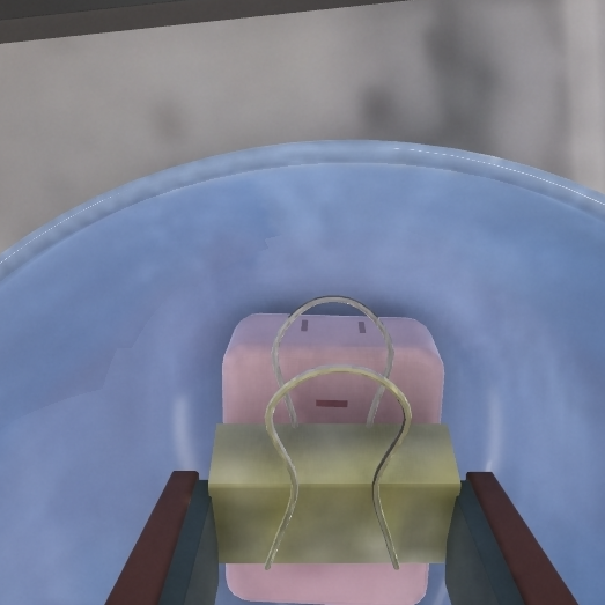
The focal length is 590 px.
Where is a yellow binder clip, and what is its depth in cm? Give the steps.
Position in the image: (347, 481)
Opposite edges: (215, 432), (448, 432)
Size in pixels = 448 − 215 = 233 px
True size ≈ 3.9 cm
Distance = focal length × true size ÷ size in pixels = 590 × 3.9 ÷ 233 = 9.9 cm
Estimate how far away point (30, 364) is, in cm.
11.2
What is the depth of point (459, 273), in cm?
13.4
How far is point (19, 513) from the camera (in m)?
0.121
